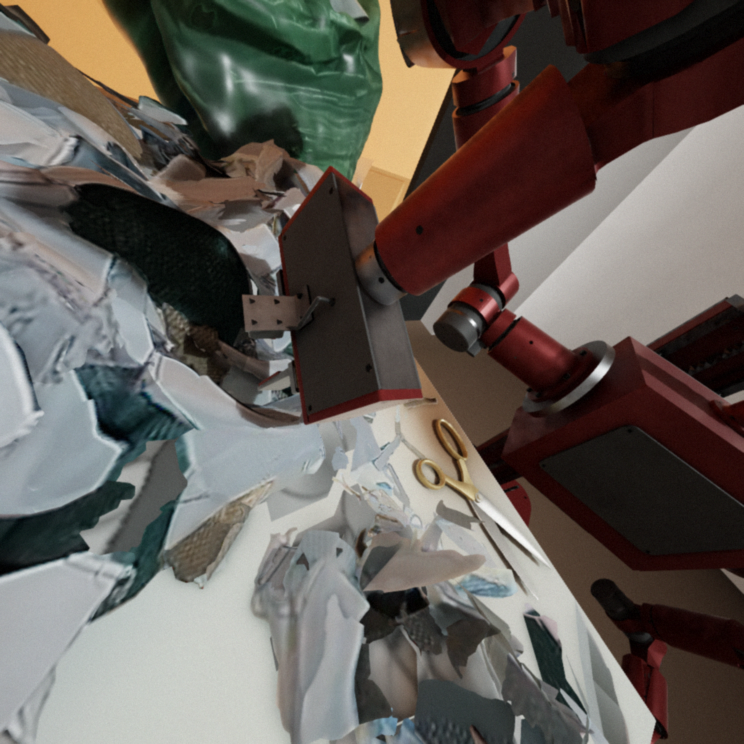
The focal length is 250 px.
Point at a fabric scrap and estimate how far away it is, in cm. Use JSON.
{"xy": [207, 341], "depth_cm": 22.2}
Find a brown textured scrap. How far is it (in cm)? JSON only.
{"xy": [209, 551], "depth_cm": 21.4}
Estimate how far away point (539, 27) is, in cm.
94.5
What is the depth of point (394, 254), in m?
0.127
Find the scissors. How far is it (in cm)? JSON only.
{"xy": [466, 487], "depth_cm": 33.8}
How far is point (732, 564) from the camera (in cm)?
37.5
